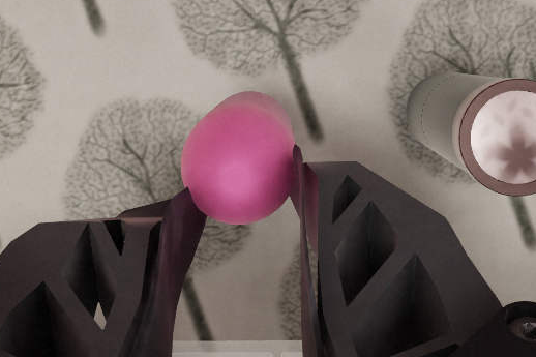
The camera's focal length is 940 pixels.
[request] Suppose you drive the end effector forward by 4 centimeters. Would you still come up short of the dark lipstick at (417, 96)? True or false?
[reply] True
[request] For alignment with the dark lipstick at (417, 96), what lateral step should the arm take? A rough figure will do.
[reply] 4 centimeters right
